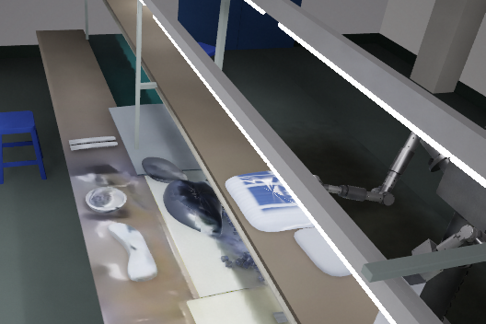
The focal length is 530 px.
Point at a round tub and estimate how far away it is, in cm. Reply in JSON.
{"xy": [105, 199], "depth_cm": 269.9}
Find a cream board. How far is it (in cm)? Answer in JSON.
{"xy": [202, 248], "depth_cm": 243.4}
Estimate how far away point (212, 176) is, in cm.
218.8
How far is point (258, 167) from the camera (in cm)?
225.0
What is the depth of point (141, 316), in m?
2.100
